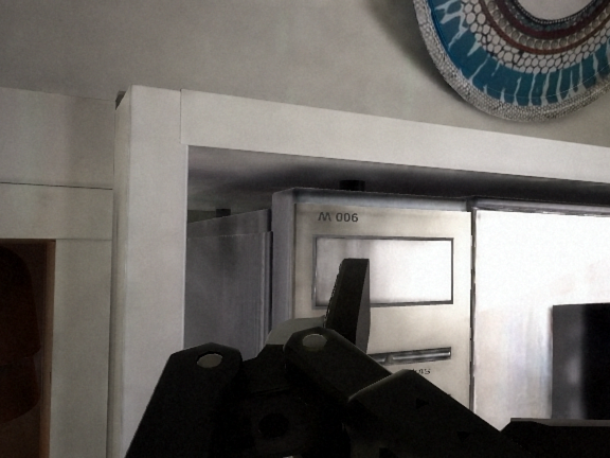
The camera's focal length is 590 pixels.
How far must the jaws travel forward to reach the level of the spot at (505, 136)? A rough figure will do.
12 cm.
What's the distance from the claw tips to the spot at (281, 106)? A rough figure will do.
11 cm.
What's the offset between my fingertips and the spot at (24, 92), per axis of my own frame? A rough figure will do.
16 cm left, 4 cm up, 4 cm forward.
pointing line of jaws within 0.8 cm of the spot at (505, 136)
No.
